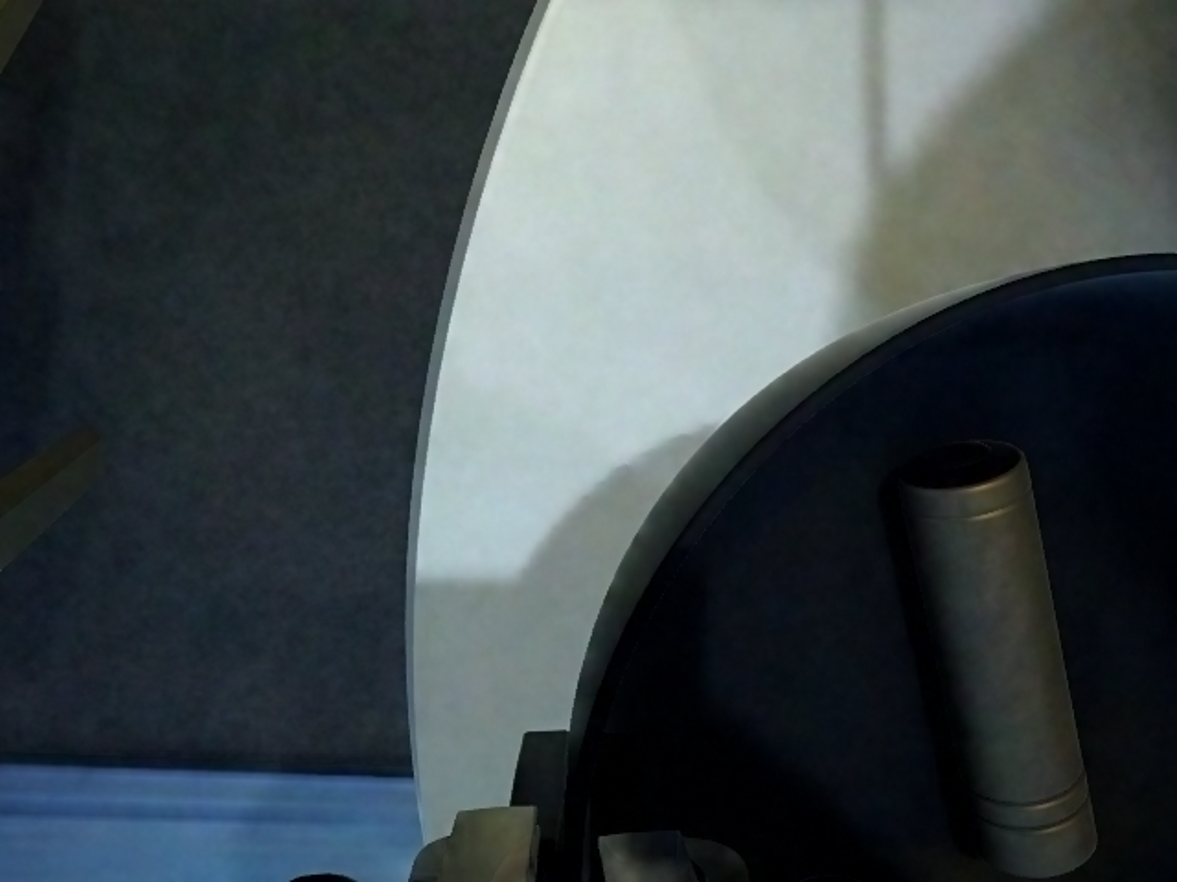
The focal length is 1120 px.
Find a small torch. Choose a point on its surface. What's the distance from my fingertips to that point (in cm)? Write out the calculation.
Where the fingertips would meet: at (580, 792), depth ≈ 17.8 cm
Small torch: at (995, 572), depth ≈ 20.5 cm
Ahead = object depth − fingertip depth = 20.5 − 17.8 = 2.7 cm
Right of the fingertips ≈ 7.6 cm
Down from the fingertips ≈ -3.2 cm
Distance = √(ahead² + right² + down²) = √(2.7² + 7.6² + (-3.2)²) = 8.7 cm
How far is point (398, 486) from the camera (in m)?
1.086
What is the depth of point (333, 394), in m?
1.054
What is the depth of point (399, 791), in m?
1.143
